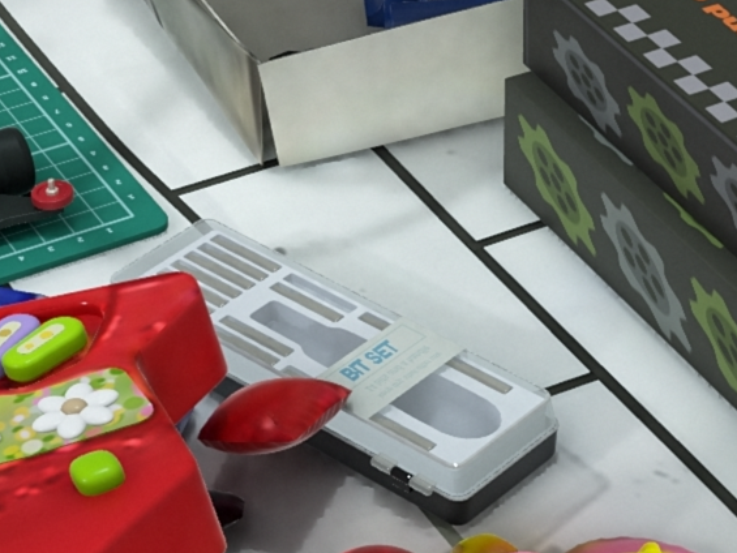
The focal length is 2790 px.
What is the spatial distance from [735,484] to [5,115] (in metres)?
0.300

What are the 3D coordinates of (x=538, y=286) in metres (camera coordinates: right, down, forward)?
(0.053, 0.003, 0.869)

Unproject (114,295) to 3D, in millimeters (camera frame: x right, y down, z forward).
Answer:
(-68, 5, 747)

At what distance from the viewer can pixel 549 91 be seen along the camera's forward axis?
88.2 centimetres

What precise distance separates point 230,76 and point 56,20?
0.350 feet

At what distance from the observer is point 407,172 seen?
922 mm

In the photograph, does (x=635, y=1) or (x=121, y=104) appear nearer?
(x=635, y=1)

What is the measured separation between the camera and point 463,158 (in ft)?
3.043

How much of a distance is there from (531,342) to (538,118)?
7.6 cm

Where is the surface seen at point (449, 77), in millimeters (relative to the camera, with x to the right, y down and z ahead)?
(27, -66, 928)

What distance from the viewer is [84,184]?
0.915 m

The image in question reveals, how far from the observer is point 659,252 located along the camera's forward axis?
2.722ft

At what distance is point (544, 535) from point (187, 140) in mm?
232

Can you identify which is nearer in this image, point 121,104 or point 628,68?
point 628,68

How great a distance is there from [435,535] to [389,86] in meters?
0.198

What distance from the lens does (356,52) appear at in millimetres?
909

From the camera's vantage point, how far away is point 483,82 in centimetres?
93.4

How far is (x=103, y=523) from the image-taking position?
65.5cm

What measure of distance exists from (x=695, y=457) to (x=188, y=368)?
157 mm

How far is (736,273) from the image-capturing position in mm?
801
